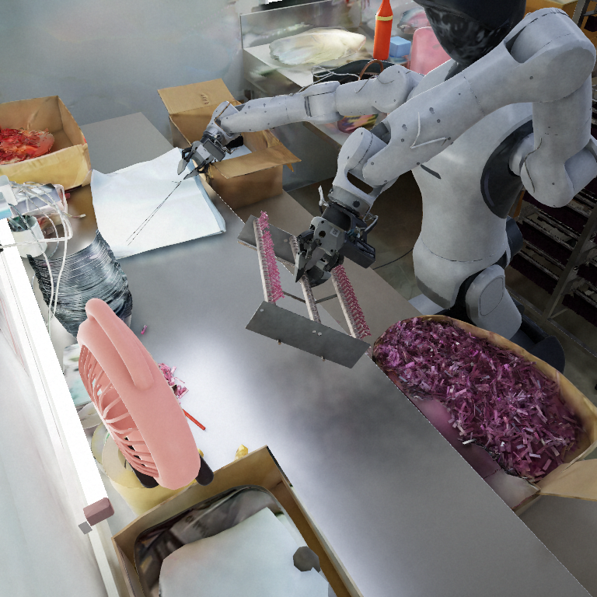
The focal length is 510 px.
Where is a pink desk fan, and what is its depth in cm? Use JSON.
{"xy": [148, 413], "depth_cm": 53.8}
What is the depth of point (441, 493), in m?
0.894
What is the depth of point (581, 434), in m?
1.049
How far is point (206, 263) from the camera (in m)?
1.344
